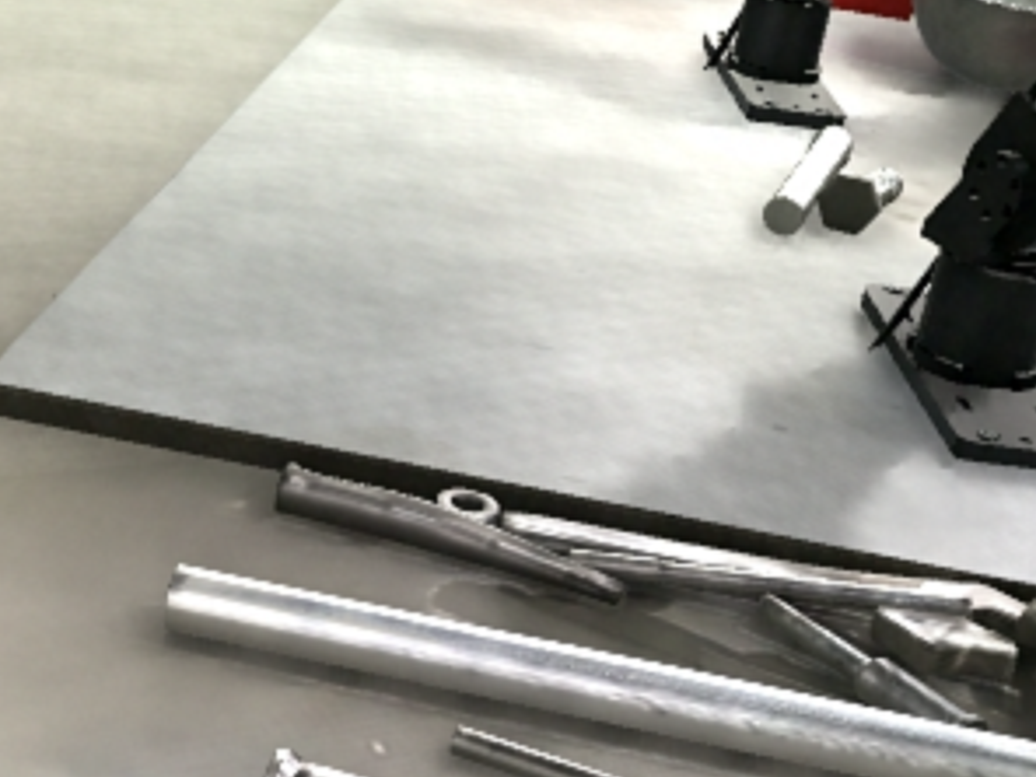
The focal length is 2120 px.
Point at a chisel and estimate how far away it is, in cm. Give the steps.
Location: (495, 551)
Endpoints: (277, 485), (615, 578)
Span in pixels = sqrt((615 - 277)**2 + (578 - 485)**2) = 351 px
True span ~ 14.6 cm
Depth = focal length * true span / span in pixels = 2120 * 14.6 / 351 = 88.2 cm
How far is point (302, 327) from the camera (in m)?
1.049
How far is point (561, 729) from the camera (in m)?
0.783
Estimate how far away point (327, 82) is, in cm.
143.3
